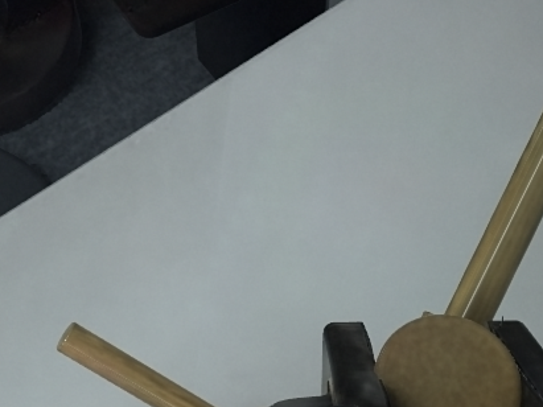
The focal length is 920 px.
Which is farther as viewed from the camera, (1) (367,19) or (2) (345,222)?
(1) (367,19)

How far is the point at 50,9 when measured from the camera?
1.449m

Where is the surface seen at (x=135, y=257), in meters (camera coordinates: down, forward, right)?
(0.033, 0.562, -0.084)

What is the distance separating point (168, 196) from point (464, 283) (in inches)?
16.16

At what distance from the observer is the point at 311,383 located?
52.8 centimetres

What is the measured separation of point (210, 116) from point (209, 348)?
158mm

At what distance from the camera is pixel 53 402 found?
52.1 centimetres

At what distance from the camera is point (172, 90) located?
1.484 meters

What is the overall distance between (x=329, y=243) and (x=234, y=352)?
0.090m

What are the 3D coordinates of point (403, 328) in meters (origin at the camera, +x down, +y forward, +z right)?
(0.020, 0.148, 0.021)

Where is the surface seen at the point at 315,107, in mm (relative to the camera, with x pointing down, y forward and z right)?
(-63, 609, 28)

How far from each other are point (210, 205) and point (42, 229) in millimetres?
106

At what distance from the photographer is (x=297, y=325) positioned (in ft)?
1.782

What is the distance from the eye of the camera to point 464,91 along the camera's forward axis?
61.5 cm

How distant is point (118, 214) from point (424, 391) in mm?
448

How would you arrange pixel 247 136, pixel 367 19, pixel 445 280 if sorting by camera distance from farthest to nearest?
pixel 367 19
pixel 247 136
pixel 445 280

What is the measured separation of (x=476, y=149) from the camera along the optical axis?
1.956ft

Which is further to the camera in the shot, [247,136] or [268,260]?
[247,136]

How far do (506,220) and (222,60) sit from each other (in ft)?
4.108

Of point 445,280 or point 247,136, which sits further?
point 247,136

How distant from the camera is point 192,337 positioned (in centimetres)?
53.9

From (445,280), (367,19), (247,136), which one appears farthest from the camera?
(367,19)

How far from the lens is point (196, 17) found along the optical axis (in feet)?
3.437
